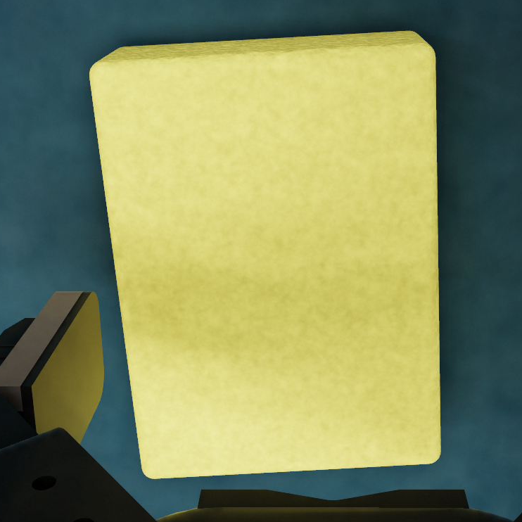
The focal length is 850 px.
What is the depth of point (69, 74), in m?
0.20
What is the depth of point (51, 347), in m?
0.13
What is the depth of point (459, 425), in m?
0.22
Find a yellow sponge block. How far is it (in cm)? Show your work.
Location: (335, 219)
Endpoints: (260, 38), (284, 471)
Apparent span = √((284 − 260)² + (471 − 38)²) = 434 px
Physical span ≈ 9.8 cm
Distance = focal length × physical span ÷ apparent span = 850 × 9.8 ÷ 434 = 19.2 cm
